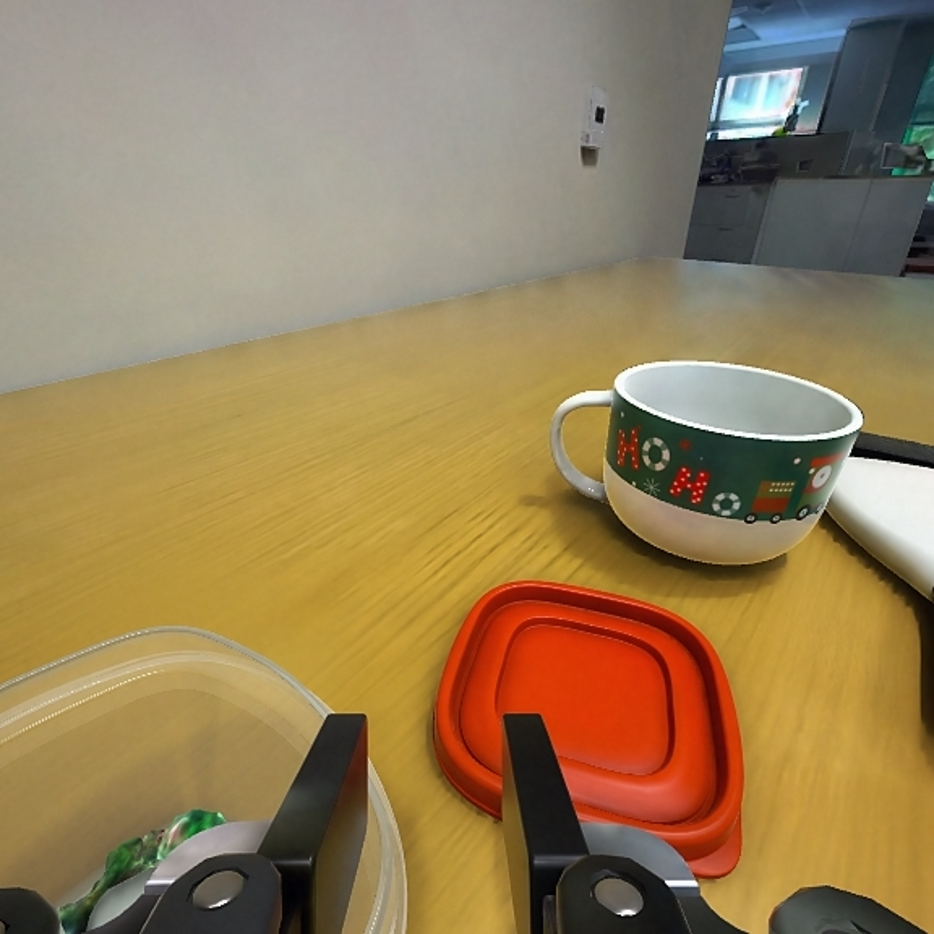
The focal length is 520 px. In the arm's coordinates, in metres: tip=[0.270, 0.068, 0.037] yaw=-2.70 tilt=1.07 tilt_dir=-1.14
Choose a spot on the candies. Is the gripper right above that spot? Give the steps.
Candies: at (122, 863)
Where the gripper would land: below the picture
Offset right in the picture ≈ -0.088 m
Offset up in the picture ≈ 0.018 m
Picture right, in the arm's axes = (cos(yaw), sin(yaw)) = (cos(-2.70), sin(-2.70)) = (-0.904, -0.427)
Picture up, in the arm's axes = (-sin(yaw), cos(yaw)) = (0.427, -0.904)
Move = offset right × picture right + offset up × picture up = -0.088 × (-0.904, -0.427) + 0.018 × (0.427, -0.904) = (0.087, 0.021) m
Target = tip + move = (0.270, 0.068) + (0.087, 0.021) = (0.357, 0.089) m
Distance to move = √(0.087² + 0.021²) = 0.089 m
Lined up (within 0.02 m)? 0.089 ≥ 0.02, so no
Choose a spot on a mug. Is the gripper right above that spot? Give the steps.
Mug: at (673, 482)
Where the gripper would land: below the picture
Offset right in the picture ≈ 0.113 m
Offset up in the picture ≈ 0.164 m
Picture right, in the arm's axes = (cos(yaw), sin(yaw)) = (cos(-2.70), sin(-2.70)) = (-0.904, -0.427)
Picture up, in the arm's axes = (-sin(yaw), cos(yaw)) = (0.427, -0.904)
Move = offset right × picture right + offset up × picture up = 0.113 × (-0.904, -0.427) + 0.164 × (0.427, -0.904) = (-0.032, -0.197) m
Target = tip + move = (0.270, 0.068) + (-0.032, -0.197) = (0.238, -0.129) m
Distance to move = √((-0.032)² + (-0.197)²) = 0.200 m
Lined up (within 0.02 m)? 0.200 ≥ 0.02, so no
